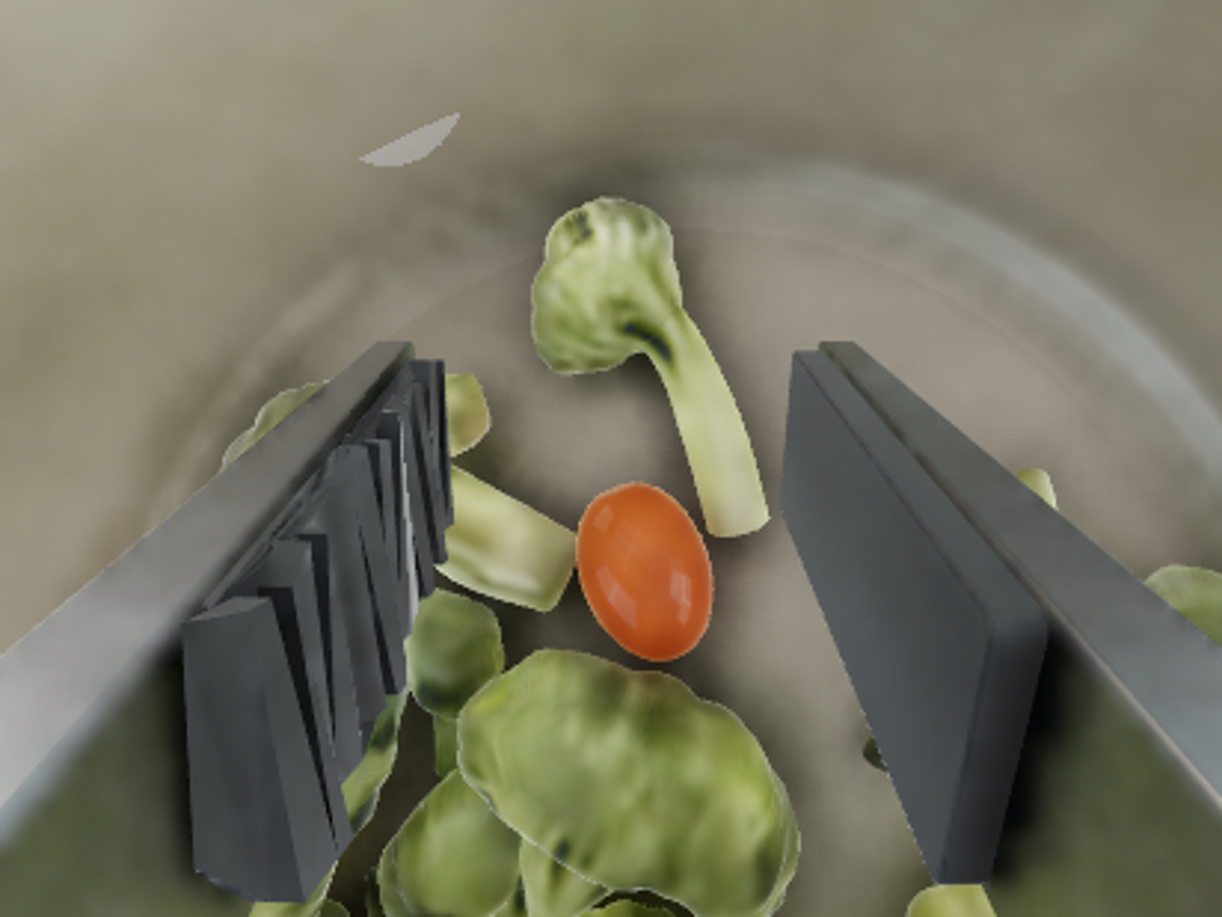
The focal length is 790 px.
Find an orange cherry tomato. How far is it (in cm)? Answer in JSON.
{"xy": [636, 538], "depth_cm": 13.0}
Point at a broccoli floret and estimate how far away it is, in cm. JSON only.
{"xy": [582, 295], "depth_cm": 13.4}
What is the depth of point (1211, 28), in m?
0.088
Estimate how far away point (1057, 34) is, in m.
0.100
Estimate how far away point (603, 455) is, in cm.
15.7
